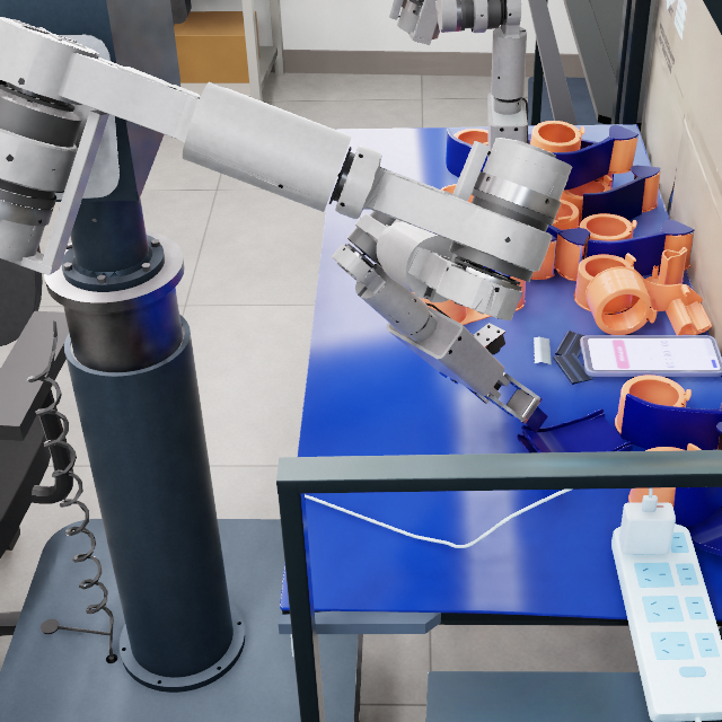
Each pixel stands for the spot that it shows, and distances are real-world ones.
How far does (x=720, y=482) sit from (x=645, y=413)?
0.35 meters

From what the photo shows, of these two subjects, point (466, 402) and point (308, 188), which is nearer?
point (308, 188)

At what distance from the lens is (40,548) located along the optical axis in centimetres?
232.3

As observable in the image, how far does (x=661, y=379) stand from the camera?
4.637 ft

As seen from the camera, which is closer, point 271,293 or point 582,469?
point 582,469

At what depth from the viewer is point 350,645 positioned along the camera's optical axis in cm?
178.6

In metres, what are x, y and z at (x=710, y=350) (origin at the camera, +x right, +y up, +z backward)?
(0.445, 0.014, -1.520)

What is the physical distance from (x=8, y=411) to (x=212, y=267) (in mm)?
1589

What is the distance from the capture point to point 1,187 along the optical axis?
852 millimetres

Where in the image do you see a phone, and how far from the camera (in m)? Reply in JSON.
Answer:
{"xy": [666, 353], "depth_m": 1.518}

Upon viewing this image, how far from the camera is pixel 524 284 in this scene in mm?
1609

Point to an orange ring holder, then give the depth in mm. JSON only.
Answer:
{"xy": [686, 299], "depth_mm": 1594}

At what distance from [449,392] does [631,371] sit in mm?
229

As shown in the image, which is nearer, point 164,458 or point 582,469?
point 582,469

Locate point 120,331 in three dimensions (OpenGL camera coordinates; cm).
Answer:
(-27.9, 3.5, -138.1)

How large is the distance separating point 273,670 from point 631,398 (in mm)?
717

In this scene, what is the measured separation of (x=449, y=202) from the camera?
86.9 cm

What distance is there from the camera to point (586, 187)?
1.83 meters

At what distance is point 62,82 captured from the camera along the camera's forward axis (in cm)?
84.2
